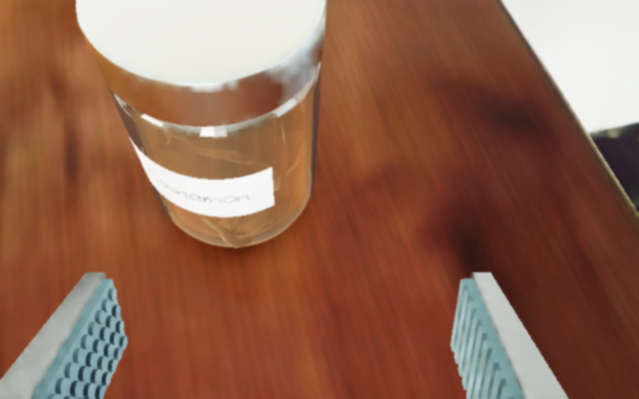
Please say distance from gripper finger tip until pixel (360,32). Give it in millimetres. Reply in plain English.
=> approx 209 mm
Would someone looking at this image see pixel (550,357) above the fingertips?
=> Nope.
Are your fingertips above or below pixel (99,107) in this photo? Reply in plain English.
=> In the photo, the fingertips are below pixel (99,107).
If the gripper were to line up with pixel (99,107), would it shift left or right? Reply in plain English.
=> Should be left.
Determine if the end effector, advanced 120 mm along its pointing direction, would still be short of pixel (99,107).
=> yep
